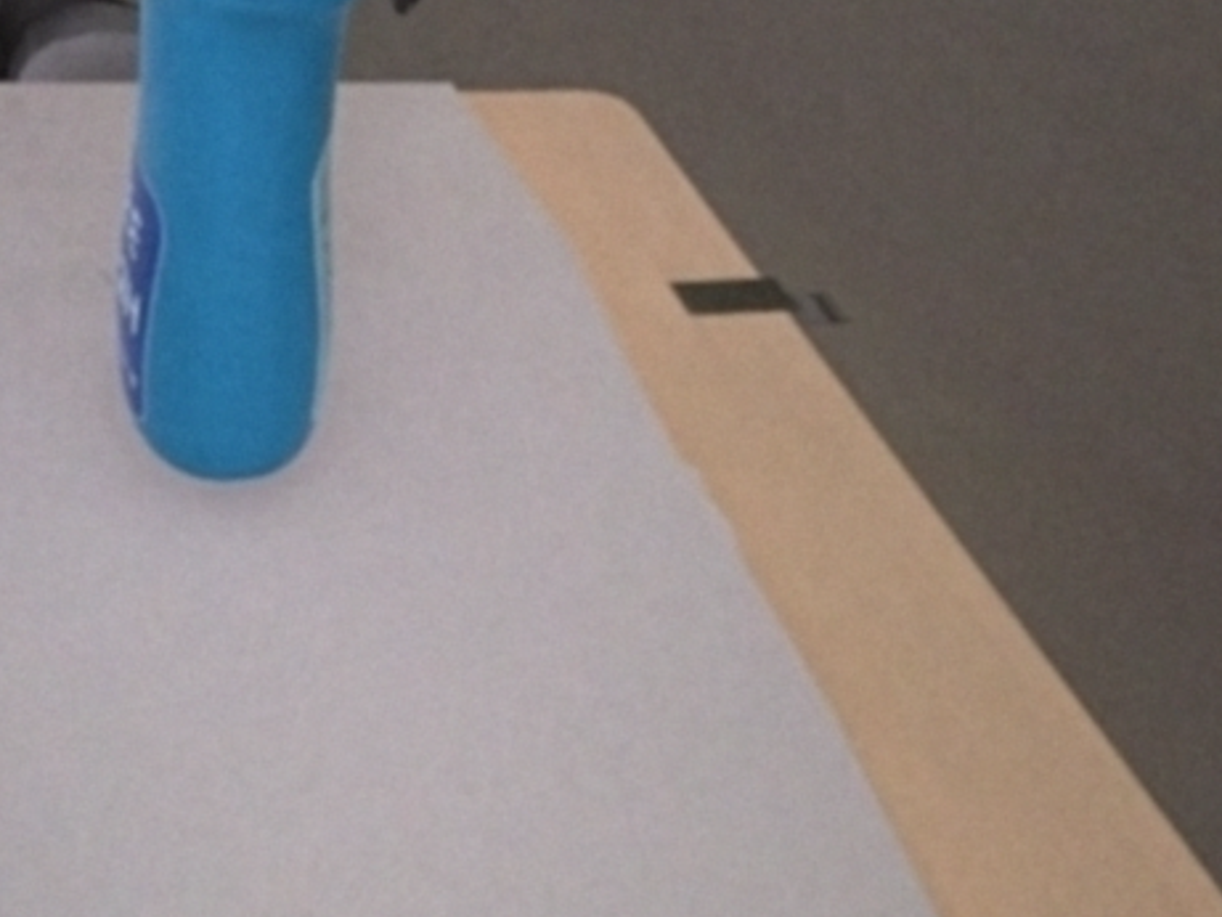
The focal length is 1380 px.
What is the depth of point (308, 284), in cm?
33.9
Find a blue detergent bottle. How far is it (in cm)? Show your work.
Position in the image: (229, 319)
Endpoints: (141, 66), (339, 69)
Span in pixels = √((339 - 141)² + (69 - 66)²) = 198 px
Actual span ≈ 4.8 cm
Distance = focal length · actual span / span in pixels = 1380 · 4.8 / 198 = 33.5 cm
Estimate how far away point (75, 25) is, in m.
0.625
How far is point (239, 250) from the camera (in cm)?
32.3
